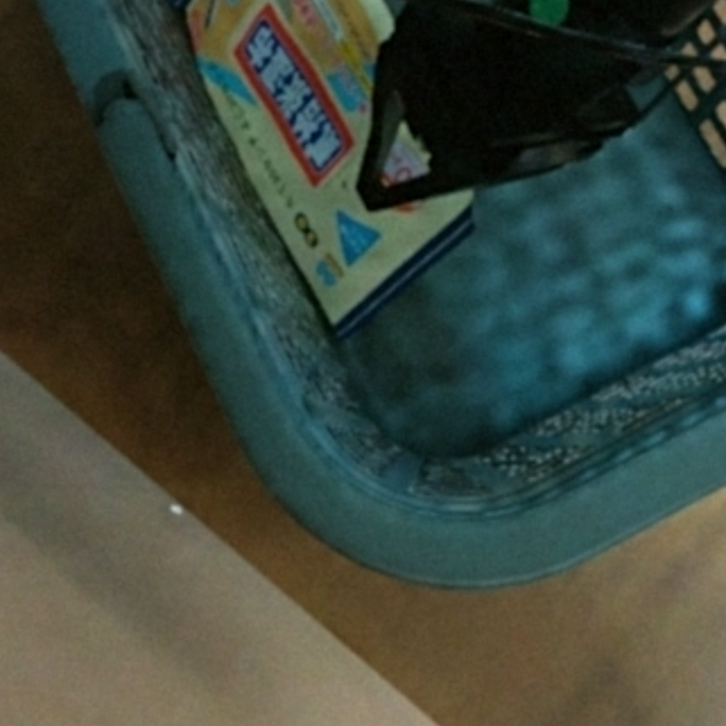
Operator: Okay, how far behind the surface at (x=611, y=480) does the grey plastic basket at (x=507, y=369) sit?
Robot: about 0.260 meters
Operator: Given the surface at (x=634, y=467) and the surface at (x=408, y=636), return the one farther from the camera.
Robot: the surface at (x=408, y=636)
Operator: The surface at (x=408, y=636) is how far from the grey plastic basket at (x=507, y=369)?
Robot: about 0.144 meters
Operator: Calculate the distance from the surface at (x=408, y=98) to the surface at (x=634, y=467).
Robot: about 0.182 meters
